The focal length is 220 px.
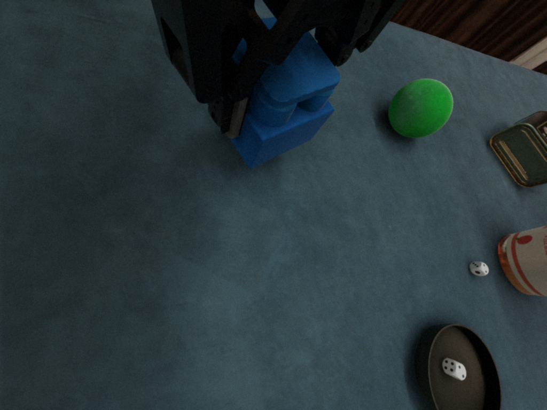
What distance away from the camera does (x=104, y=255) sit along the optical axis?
0.144m

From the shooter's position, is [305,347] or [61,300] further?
[305,347]

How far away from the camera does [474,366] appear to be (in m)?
0.198

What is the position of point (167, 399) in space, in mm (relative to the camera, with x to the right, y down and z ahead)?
(-65, 119, 132)

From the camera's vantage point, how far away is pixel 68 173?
0.499ft

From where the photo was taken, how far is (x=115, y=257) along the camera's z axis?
0.146m

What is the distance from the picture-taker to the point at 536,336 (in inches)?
9.65

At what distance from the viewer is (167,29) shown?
7.9cm

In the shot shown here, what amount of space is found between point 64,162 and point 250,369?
19.6cm

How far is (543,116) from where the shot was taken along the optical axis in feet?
1.049

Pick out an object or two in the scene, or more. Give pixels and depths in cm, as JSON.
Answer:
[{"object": "white die", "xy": [458, 371], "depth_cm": 17.8}, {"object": "green ball", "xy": [407, 113], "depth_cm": 24.0}]

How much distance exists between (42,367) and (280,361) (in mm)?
141

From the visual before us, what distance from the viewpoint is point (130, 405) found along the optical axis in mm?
127

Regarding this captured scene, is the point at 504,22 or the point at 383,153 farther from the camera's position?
the point at 504,22

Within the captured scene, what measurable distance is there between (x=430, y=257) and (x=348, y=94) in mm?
213

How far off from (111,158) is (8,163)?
0.057 m

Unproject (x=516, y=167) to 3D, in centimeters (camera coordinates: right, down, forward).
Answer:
(36.3, -5.6, 32.2)

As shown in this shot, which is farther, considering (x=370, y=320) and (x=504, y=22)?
(x=504, y=22)
